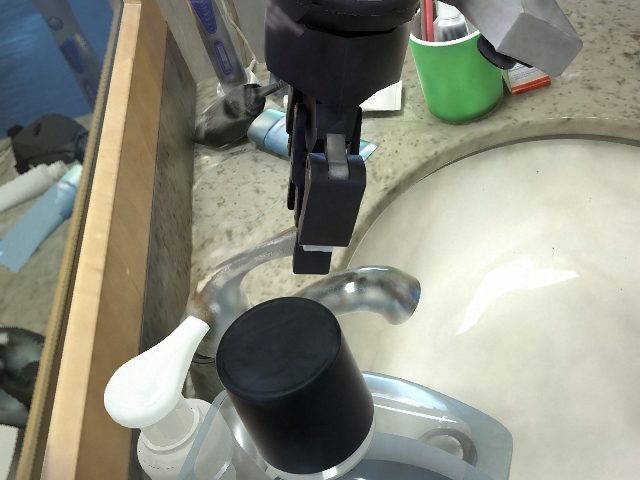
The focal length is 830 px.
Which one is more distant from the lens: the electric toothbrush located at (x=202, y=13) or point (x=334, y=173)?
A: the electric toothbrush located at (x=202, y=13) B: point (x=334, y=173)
A: the electric toothbrush located at (x=202, y=13)

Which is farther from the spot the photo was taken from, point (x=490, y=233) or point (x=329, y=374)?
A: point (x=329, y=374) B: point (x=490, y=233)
B: point (x=490, y=233)

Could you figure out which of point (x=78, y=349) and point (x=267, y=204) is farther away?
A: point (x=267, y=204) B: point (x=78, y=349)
A: point (x=267, y=204)

